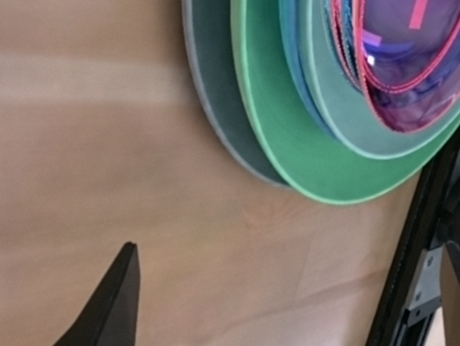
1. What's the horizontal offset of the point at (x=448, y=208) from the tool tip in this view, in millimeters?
I'd say 120 mm to the right.
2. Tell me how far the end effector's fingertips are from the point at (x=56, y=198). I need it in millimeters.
The point at (x=56, y=198) is 127 mm away.
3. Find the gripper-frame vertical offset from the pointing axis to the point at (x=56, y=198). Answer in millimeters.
Go 37 mm down.
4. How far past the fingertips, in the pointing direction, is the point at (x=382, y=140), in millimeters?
162 mm more.
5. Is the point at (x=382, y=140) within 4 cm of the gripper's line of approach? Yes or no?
no
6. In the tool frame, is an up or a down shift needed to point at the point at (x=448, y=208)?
The gripper should go down.
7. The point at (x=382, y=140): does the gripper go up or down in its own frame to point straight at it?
It's down.
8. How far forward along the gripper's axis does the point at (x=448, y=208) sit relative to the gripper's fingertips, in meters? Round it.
0.27 m from the fingertips.
